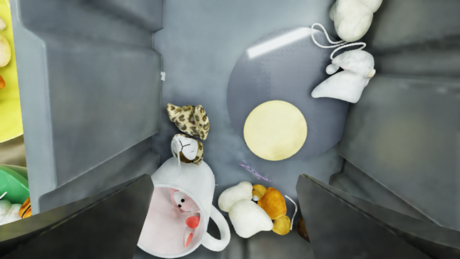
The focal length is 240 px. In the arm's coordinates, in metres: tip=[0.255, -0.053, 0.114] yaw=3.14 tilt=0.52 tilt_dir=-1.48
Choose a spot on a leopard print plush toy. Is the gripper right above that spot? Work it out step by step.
Leopard print plush toy: pixel (191, 121)
Where the gripper would land: (235, 118)
Offset right in the image: about -0.047 m
Offset up in the image: about 0.001 m
Image right, in the arm's axes = (cos(yaw), sin(yaw)) = (cos(3.14), sin(3.14)) = (-1.000, 0.002)
Image up, in the arm's axes = (-sin(yaw), cos(yaw)) = (-0.002, -1.000)
Move = offset right * image right + offset up * image up = -0.047 * (-1.000, 0.002) + 0.001 * (-0.002, -1.000) = (0.047, -0.001) m
New position = tip + move = (0.255, -0.053) + (0.047, -0.001) = (0.302, -0.054) m
Distance to move = sqrt(0.047^2 + (-0.001)^2) = 0.047 m
Lined up (within 0.02 m)? 0.047 >= 0.02, so no
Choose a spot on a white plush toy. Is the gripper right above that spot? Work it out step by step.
White plush toy: pixel (247, 213)
Where the gripper would land: (235, 118)
Offset right in the image: about 0.015 m
Offset up in the image: about -0.101 m
Image right, in the arm's axes = (cos(yaw), sin(yaw)) = (cos(3.14), sin(3.14)) = (-1.000, 0.002)
Image up, in the arm's axes = (-sin(yaw), cos(yaw)) = (-0.002, -1.000)
Move = offset right * image right + offset up * image up = 0.015 * (-1.000, 0.002) + (-0.101) * (-0.002, -1.000) = (-0.015, 0.101) m
New position = tip + move = (0.255, -0.053) + (-0.015, 0.101) = (0.240, 0.048) m
Distance to move = sqrt((-0.015)^2 + 0.101^2) = 0.102 m
Lined up (within 0.02 m)? 0.102 >= 0.02, so no
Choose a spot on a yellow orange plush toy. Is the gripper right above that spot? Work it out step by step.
Yellow orange plush toy: pixel (275, 205)
Where the gripper would land: (235, 118)
Offset right in the image: about 0.048 m
Offset up in the image: about -0.095 m
Image right, in the arm's axes = (cos(yaw), sin(yaw)) = (cos(3.14), sin(3.14)) = (-1.000, 0.002)
Image up, in the arm's axes = (-sin(yaw), cos(yaw)) = (-0.002, -1.000)
Move = offset right * image right + offset up * image up = 0.048 * (-1.000, 0.002) + (-0.095) * (-0.002, -1.000) = (-0.048, 0.095) m
New position = tip + move = (0.255, -0.053) + (-0.048, 0.095) = (0.207, 0.042) m
Distance to move = sqrt((-0.048)^2 + 0.095^2) = 0.106 m
Lined up (within 0.02 m)? 0.106 >= 0.02, so no
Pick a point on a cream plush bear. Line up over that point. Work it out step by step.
Cream plush bear: pixel (357, 25)
Where the gripper would land: (235, 118)
Offset right in the image: about 0.116 m
Offset up in the image: about 0.095 m
Image right, in the arm's axes = (cos(yaw), sin(yaw)) = (cos(3.14), sin(3.14)) = (-1.000, 0.002)
Image up, in the arm's axes = (-sin(yaw), cos(yaw)) = (-0.002, -1.000)
Move = offset right * image right + offset up * image up = 0.116 * (-1.000, 0.002) + 0.095 * (-0.002, -1.000) = (-0.116, -0.095) m
New position = tip + move = (0.255, -0.053) + (-0.116, -0.095) = (0.139, -0.148) m
Distance to move = sqrt((-0.116)^2 + (-0.095)^2) = 0.150 m
Already lined up (within 0.02 m)? 0.150 >= 0.02, so no
